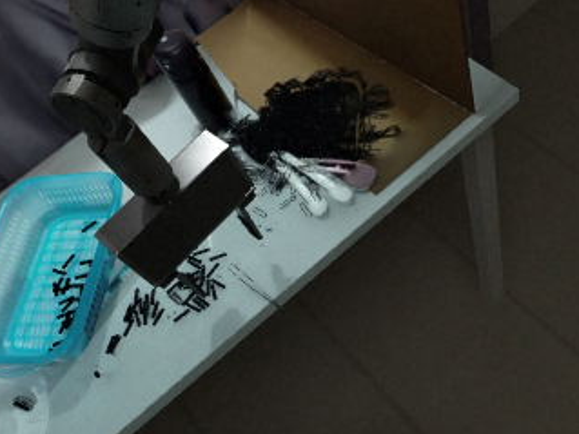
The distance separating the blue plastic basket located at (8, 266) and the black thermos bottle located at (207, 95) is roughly 38.7 cm.
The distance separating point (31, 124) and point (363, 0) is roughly 59.4 cm.
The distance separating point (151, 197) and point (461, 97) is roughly 46.8 cm.
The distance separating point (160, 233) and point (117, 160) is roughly 10.7 cm.
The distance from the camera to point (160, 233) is 68.8 cm.
